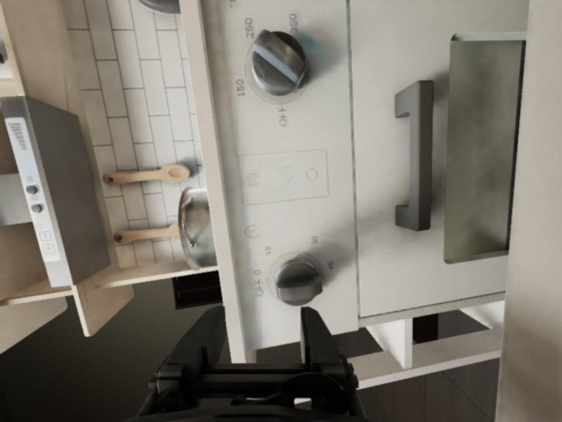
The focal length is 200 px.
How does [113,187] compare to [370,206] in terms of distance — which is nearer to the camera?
[370,206]

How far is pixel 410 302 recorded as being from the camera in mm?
209

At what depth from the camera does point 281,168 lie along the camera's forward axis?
6.78 inches

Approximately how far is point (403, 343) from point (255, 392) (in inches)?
8.49

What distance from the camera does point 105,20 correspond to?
1.164 feet

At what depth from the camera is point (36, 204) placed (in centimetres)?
28.4

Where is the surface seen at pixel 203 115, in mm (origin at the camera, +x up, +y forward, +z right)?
(71, 149, -58)

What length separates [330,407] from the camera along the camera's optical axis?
8.6 centimetres

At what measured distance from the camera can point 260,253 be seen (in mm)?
180

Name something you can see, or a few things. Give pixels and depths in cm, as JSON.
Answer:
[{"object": "oven knob", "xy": [283, 77], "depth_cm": 15.0}, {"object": "wooden spoon", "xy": [171, 174], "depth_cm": 38.6}]

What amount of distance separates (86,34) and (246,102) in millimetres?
433

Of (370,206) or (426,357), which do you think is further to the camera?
(426,357)

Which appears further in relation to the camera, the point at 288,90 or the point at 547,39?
the point at 288,90

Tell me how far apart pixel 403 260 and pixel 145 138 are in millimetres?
471

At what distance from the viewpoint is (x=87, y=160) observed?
36.0 cm

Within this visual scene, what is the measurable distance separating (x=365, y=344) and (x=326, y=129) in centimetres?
132.5

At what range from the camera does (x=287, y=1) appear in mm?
155

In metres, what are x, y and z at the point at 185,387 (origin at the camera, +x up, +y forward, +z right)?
(-0.082, 0.094, -0.045)
